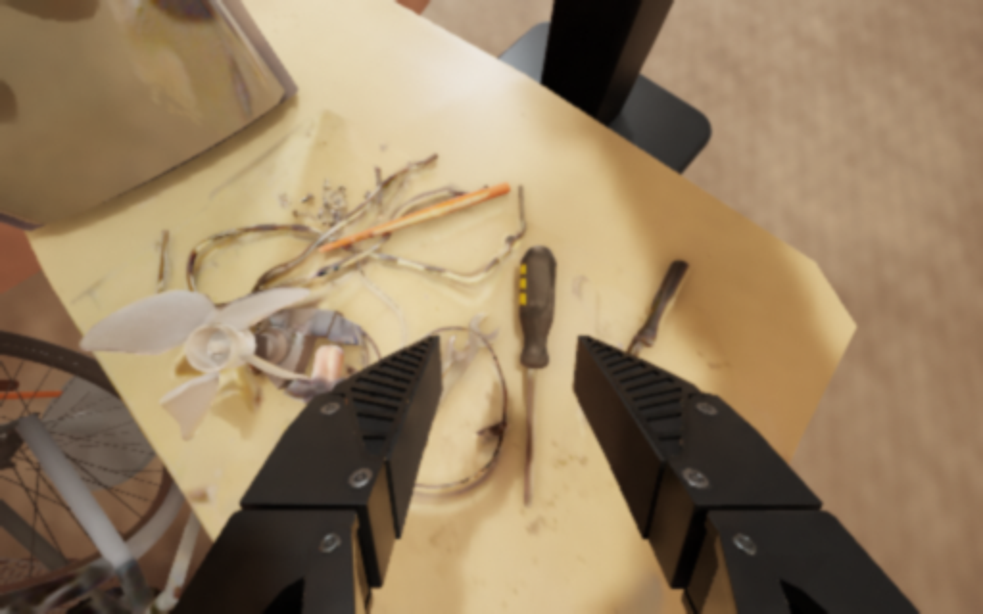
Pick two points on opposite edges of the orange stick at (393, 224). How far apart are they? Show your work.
Physical span ≈ 17.6 cm
Edge pixels: (319, 249), (510, 186)
Apparent span = √((510 − 319)² + (249 − 186)²) = 201 px
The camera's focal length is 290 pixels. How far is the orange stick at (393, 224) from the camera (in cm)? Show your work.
Distance = focal length × physical span ÷ apparent span = 290 × 17.6 ÷ 201 = 25.4 cm
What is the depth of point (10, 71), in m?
0.182
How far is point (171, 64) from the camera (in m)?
0.220
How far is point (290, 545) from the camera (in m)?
0.048
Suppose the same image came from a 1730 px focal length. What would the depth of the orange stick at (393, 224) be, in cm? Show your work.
Distance = focal length × physical span ÷ apparent span = 1730 × 17.6 ÷ 201 = 151.5 cm
